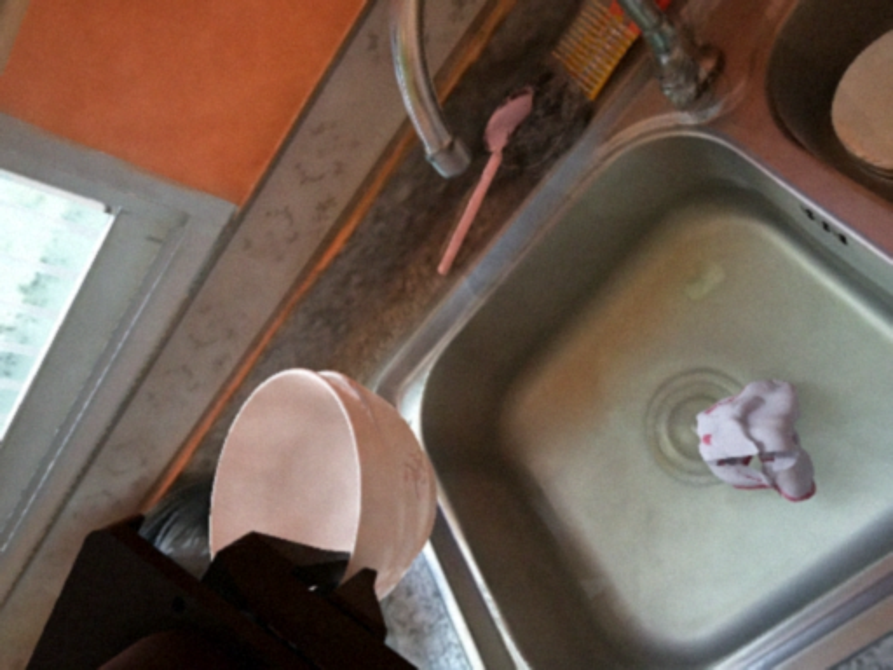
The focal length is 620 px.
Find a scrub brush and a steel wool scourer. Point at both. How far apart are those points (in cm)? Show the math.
Scrub brush: at (616, 54), depth ≈ 52.9 cm
Steel wool scourer: at (524, 147), depth ≈ 54.7 cm
Offset across the image ≈ 10.7 cm
Depth offset = 54.7 - 52.9 = 1.8 cm
Total distance = sqrt(offset across the image^2 + depth offset^2) = sqrt(10.7^2 + 1.8^2) = 10.9 cm
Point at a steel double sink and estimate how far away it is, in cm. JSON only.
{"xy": [754, 116], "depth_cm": 47.5}
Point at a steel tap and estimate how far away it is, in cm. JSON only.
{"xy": [452, 154], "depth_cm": 34.9}
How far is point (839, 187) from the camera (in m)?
0.422
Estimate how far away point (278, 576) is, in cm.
17.2
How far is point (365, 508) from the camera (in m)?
0.228
